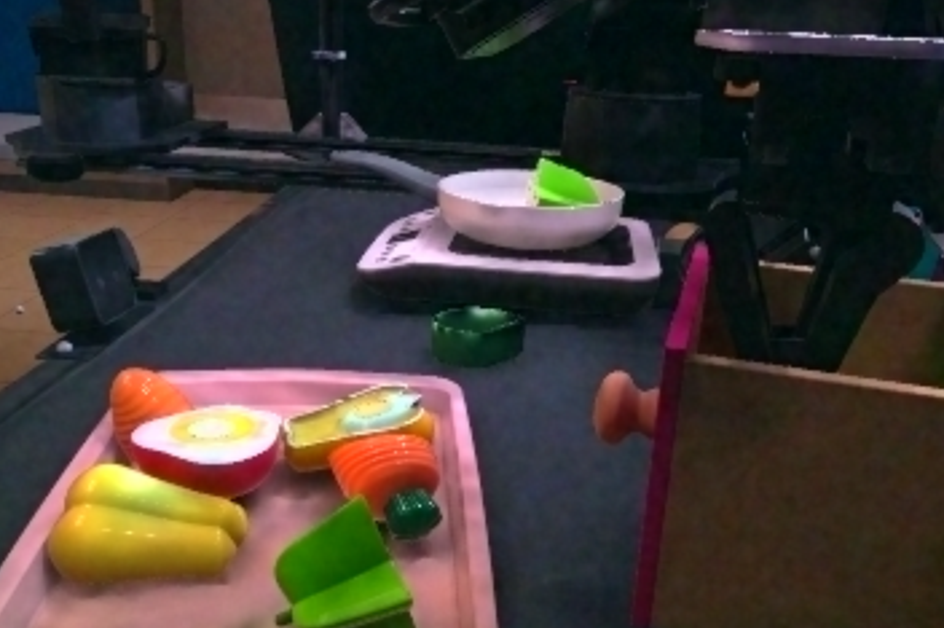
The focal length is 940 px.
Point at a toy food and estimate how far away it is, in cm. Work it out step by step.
Pixel: (392, 460)
Opposite edges: (375, 437), (410, 541)
Size in pixels = sqrt((410 - 375)**2 + (541 - 437)**2) = 110 px
Physical size ~ 3.8 cm
Depth = focal length * physical size / size in pixels = 940 * 3.8 / 110 = 32.5 cm
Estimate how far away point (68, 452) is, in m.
0.38
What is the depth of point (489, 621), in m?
0.27
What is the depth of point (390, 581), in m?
0.25
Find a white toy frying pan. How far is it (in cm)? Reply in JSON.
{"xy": [497, 194], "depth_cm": 64.4}
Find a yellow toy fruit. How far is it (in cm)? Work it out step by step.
Pixel: (151, 519)
Opposite edges: (56, 523), (249, 523)
Size in pixels = 249 - 56 = 193 px
Physical size ~ 5.9 cm
Depth = focal length * physical size / size in pixels = 940 * 5.9 / 193 = 28.7 cm
